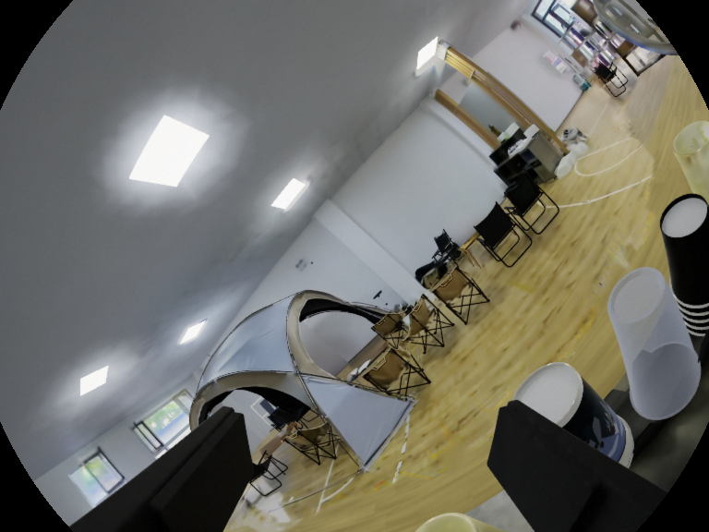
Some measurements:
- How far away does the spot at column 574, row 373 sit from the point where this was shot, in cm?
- 13.4 centimetres
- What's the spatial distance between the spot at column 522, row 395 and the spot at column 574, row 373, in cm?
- 4.8 centimetres
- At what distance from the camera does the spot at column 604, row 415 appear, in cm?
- 11.3 centimetres
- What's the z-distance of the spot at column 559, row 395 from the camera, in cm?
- 13.2 centimetres
